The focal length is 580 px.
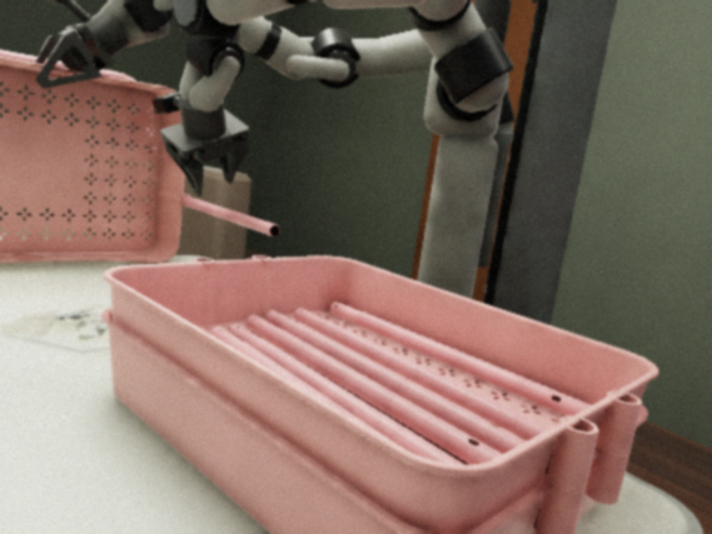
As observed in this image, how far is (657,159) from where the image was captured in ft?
7.347

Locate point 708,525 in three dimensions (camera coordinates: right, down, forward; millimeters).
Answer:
(1025, 754, 1621)

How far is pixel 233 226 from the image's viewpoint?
2.384 m

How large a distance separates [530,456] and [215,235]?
7.051ft

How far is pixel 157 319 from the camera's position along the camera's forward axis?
1.483 feet

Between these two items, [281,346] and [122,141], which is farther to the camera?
[122,141]

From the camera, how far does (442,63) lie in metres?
0.779

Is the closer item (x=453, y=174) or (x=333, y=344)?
(x=333, y=344)

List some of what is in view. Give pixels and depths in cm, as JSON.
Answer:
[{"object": "pink tray", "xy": [263, 484], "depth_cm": 36.8}, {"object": "pink basket", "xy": [57, 150], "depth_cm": 94.6}, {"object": "pink rod", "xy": [205, 206], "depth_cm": 94.8}]

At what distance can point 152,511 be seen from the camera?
0.381 metres

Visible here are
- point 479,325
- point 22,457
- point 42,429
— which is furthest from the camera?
point 479,325

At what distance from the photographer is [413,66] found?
1.063 m

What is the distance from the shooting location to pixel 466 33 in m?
0.761

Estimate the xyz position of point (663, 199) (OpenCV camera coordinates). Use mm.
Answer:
(1223, -268, 2226)

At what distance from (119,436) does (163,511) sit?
0.340ft

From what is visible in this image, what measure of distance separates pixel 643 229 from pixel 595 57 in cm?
165.9

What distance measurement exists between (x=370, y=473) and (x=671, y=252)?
2.283 metres

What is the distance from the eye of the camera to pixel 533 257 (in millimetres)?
927
